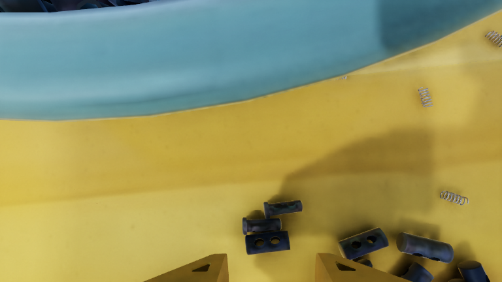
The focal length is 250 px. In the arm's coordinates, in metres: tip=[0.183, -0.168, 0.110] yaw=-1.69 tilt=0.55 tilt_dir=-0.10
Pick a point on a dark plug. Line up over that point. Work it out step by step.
Dark plug: pixel (265, 223)
Where the gripper would land: (270, 251)
Gap right in the picture ≈ -0.002 m
Gap up in the picture ≈ 0.011 m
Picture right, in the arm's axes = (cos(yaw), sin(yaw)) = (cos(-1.69), sin(-1.69)) = (-0.119, -0.993)
Picture up, in the arm's axes = (-sin(yaw), cos(yaw)) = (0.993, -0.119)
Move = gap right · picture right + gap up · picture up = -0.002 · (-0.119, -0.993) + 0.011 · (0.993, -0.119) = (0.011, 0.001) m
Goal = tip + move = (0.183, -0.168) + (0.011, 0.001) = (0.194, -0.167) m
Length of the move = √(0.011² + 0.001²) = 0.011 m
Lined up to begin with (within 0.02 m)? 0.011 < 0.02, so yes
